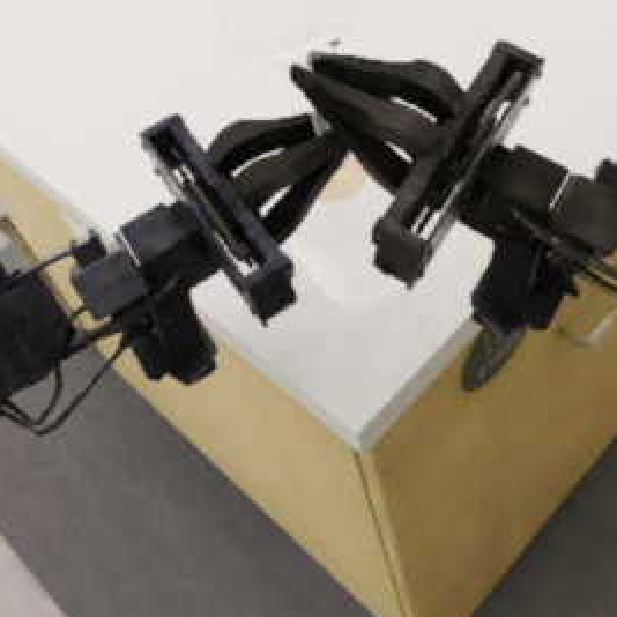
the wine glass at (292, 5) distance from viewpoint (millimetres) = 474
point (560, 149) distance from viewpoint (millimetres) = 685
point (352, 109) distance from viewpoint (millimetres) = 466
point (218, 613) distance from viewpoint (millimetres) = 1464
